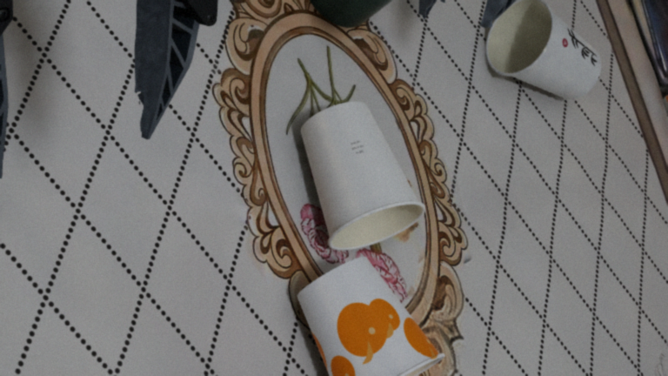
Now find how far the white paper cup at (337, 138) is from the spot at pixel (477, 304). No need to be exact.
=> It's about 8 in.
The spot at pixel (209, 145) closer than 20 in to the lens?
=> nope
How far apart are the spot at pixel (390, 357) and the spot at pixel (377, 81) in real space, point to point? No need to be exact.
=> I get 11 in.
